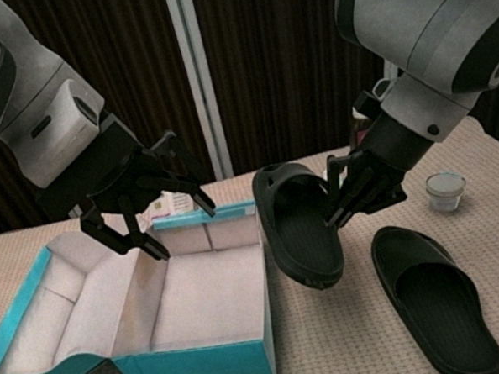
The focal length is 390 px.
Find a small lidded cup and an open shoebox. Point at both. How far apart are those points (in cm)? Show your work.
Small lidded cup: at (438, 208), depth: about 73.6 cm
Open shoebox: at (224, 311), depth: about 68.6 cm
Offset in the image plane: about 44.1 cm
Depth offset = 73.6 - 68.6 = 5.0 cm
Straight-line distance = sqrt(offset in the image plane^2 + depth offset^2) = sqrt(44.1^2 + 5.0^2) = 44.4 cm
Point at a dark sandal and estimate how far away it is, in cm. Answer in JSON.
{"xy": [290, 197], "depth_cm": 65.2}
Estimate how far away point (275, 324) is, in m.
0.64
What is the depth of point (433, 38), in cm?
35.2
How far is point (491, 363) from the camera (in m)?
0.49
